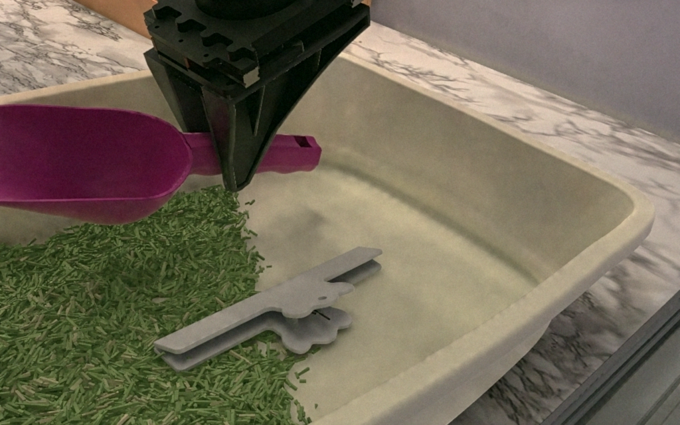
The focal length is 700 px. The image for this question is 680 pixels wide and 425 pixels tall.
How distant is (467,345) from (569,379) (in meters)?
0.146

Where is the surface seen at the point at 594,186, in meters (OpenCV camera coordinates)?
(0.140, -0.014, 0.387)

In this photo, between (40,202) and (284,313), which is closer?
(40,202)

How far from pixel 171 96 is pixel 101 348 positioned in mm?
137

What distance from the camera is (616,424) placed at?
1.324ft

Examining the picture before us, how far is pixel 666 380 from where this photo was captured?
44.2 cm

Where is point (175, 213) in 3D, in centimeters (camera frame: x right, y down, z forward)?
(-10.2, 0.1, 43.4)

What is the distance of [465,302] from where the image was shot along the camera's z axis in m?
0.406

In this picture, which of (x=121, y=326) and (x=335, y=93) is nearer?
(x=121, y=326)

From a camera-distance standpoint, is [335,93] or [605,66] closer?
[335,93]

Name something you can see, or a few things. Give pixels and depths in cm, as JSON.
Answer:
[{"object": "purple scoop", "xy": [88, 152], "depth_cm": 36.8}, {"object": "grey bag clip", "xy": [314, 291], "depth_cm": 36.2}]

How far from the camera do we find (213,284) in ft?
1.238

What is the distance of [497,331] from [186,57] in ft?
0.643

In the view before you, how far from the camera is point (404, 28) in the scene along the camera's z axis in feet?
3.011

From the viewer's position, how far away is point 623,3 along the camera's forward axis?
714mm

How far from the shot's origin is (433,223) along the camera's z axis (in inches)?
18.76

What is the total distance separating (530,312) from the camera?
27.0 centimetres

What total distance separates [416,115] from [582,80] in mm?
379
